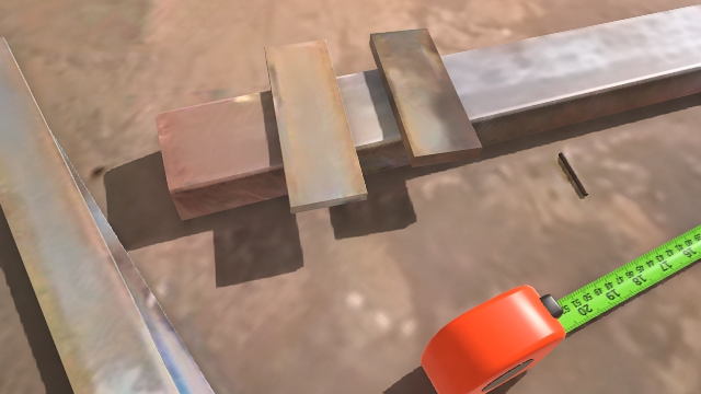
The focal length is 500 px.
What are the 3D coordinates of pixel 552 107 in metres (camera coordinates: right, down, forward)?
(0.163, -0.072, 0.408)

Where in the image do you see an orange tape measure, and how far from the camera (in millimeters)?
(487, 349), 254 millimeters

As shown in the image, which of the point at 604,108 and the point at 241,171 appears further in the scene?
the point at 604,108

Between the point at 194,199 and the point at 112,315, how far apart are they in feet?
0.295

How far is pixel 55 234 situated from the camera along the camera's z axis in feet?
1.123

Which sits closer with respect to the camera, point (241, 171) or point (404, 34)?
point (241, 171)

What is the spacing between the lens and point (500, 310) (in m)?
0.265

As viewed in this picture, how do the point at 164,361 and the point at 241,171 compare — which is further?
the point at 241,171

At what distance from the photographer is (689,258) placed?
14.29 inches

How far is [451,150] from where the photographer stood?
1.146 ft

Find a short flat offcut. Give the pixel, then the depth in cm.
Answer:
(331, 162), 34.3 cm

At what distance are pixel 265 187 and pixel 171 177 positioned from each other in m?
0.065

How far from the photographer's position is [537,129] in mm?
427

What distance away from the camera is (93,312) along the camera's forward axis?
0.312m

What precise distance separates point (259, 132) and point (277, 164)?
0.106 ft

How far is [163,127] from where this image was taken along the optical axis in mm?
365

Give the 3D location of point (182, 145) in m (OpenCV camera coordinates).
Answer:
(-0.119, -0.037, 0.357)

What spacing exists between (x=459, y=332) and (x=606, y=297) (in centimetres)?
14.3

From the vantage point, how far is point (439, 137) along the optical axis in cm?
35.6
